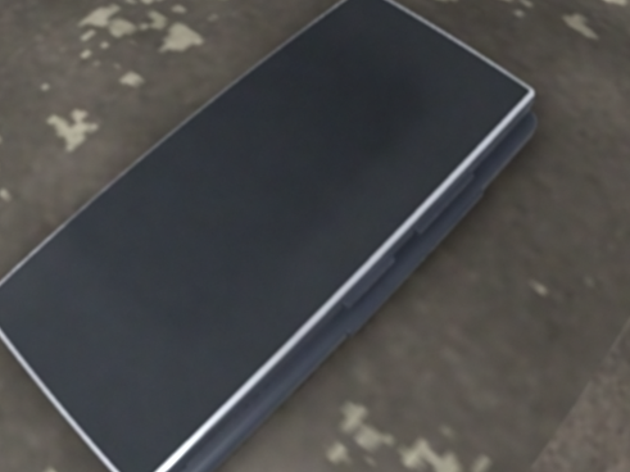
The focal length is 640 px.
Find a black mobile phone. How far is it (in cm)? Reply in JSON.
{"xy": [178, 331], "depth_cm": 16.1}
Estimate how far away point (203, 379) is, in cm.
15.6
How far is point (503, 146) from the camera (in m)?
0.193
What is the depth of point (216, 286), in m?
0.166
